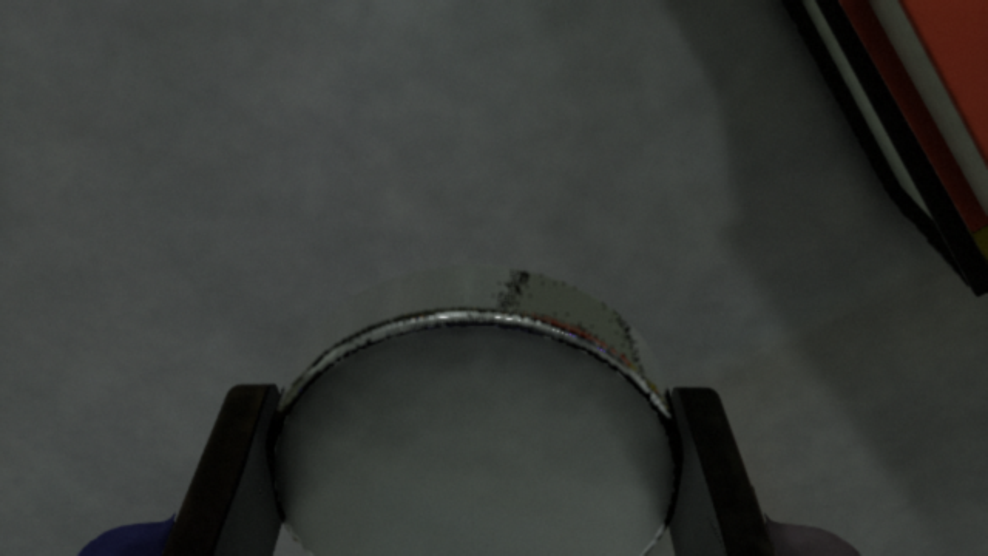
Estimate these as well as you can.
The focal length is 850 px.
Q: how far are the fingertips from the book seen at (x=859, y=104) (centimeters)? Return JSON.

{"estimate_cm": 14.2}

